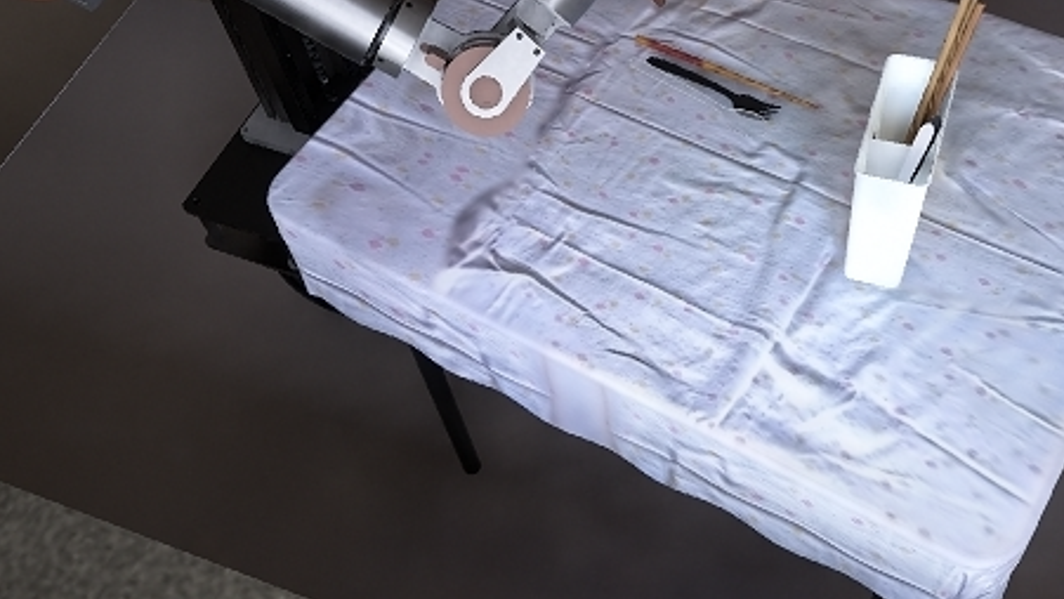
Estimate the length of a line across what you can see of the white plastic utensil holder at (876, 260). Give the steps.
Real size ≈ 21.7 cm
Opposite edges: (865, 282), (921, 59)
Size in the image = √((921 - 865)² + (282 - 59)²) = 230 px
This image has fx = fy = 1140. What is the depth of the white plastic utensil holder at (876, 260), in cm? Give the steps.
Distance from the camera = focal length · real size / size in the image = 1140 · 21.7 / 230 = 107.6 cm
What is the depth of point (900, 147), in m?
1.056
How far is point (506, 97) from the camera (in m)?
0.827
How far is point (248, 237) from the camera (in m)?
1.819
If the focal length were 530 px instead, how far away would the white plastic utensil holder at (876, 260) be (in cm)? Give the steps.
Distance from the camera = focal length · real size / size in the image = 530 · 21.7 / 230 = 50.0 cm
